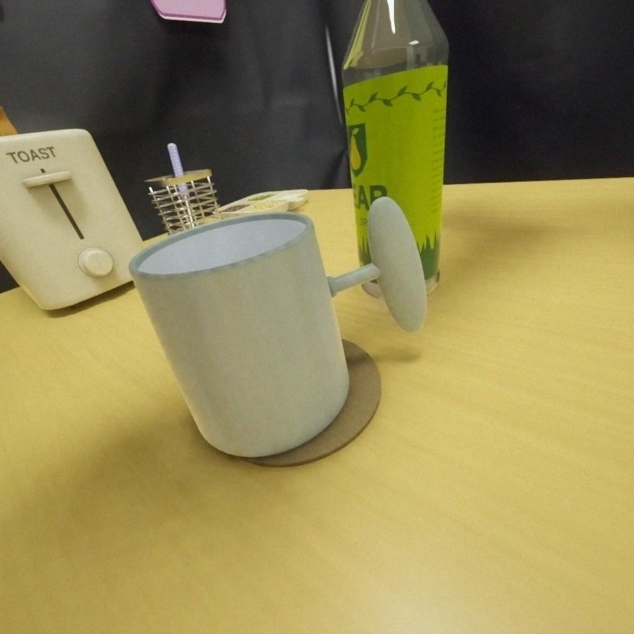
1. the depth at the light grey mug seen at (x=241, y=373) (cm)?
12.0
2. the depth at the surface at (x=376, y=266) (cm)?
15.1
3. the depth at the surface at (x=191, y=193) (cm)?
76.1
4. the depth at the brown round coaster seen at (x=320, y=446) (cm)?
14.5
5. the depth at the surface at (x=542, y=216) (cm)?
36.0
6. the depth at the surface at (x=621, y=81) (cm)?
69.5
